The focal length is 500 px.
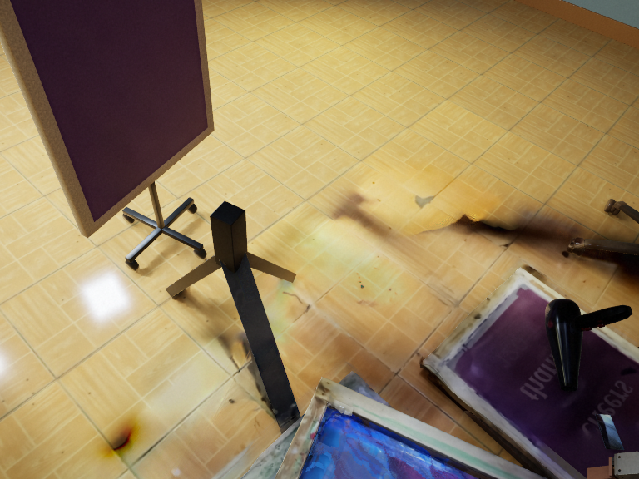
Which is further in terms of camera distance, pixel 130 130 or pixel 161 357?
pixel 161 357

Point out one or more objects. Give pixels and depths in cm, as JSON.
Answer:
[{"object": "card", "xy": [610, 436], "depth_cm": 123.4}, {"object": "black hair dryer", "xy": [564, 344], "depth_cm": 132.1}]

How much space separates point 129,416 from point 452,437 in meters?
0.764

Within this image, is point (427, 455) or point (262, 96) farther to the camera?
point (262, 96)

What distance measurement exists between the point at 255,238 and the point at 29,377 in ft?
2.387

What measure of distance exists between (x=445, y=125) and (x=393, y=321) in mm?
1026

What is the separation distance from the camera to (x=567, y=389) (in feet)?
4.291

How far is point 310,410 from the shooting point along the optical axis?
1133mm

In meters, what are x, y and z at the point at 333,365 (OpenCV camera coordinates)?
(0.037, 0.338, 1.355)

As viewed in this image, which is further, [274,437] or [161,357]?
[161,357]

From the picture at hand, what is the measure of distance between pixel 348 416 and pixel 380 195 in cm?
87.4

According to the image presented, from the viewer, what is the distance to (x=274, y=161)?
1885 millimetres

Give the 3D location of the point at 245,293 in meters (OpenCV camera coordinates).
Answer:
(-0.160, 0.117, 1.083)

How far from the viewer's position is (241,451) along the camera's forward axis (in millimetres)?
1193

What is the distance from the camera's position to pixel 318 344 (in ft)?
4.570

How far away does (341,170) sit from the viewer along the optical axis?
1.883 meters

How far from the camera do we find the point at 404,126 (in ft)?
6.865

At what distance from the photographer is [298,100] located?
2160 mm
